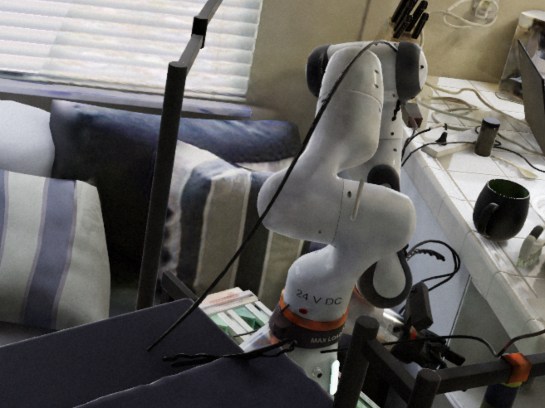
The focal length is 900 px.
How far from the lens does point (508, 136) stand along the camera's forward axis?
7.994 ft

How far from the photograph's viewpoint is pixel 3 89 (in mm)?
2577

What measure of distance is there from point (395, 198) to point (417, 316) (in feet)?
1.215

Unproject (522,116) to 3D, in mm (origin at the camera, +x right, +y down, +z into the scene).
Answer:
(709, -249, 2605)

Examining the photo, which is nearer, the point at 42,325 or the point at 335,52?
the point at 335,52

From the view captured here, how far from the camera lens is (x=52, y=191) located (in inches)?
88.04

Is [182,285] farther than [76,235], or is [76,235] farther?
[76,235]

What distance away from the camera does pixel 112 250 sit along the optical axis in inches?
99.52

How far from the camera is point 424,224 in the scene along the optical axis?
2.139 meters

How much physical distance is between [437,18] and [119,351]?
1.708m

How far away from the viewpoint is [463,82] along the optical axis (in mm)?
2797

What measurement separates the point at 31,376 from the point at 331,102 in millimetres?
646

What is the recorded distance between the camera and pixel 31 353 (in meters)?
1.339

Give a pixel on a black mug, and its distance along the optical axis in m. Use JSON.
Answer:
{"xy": [502, 207], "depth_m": 1.808}

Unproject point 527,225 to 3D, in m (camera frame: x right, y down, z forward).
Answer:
(0.542, 0.047, 1.960)

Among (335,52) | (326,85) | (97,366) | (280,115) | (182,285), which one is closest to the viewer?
(97,366)

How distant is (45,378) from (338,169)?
57.4 cm

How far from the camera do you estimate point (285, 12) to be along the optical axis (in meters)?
2.648
